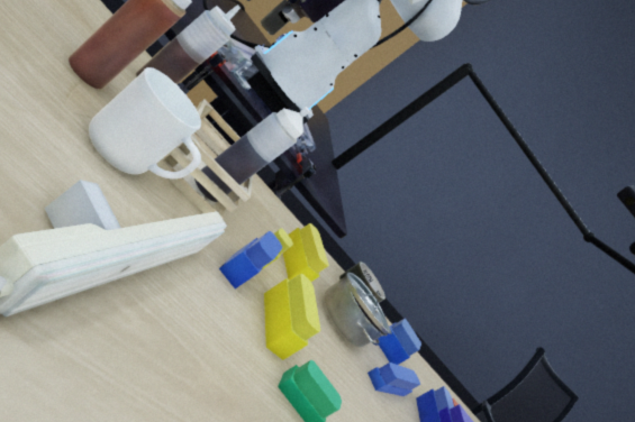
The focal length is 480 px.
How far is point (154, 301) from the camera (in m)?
0.429
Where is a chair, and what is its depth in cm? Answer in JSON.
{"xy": [538, 363], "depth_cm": 206.1}
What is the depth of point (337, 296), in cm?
76.5
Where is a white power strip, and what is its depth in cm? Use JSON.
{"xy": [48, 272], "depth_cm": 28.3}
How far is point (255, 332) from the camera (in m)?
0.546
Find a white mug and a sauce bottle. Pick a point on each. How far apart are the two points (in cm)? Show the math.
White mug: at (144, 141), depth: about 48.5 cm
Sauce bottle: at (253, 157), depth: about 61.4 cm
Gap across the image: about 9.1 cm
Depth gap = 61.4 - 48.5 = 12.9 cm
Distance = sqrt(gap across the image^2 + depth gap^2) = sqrt(9.1^2 + 12.9^2) = 15.8 cm
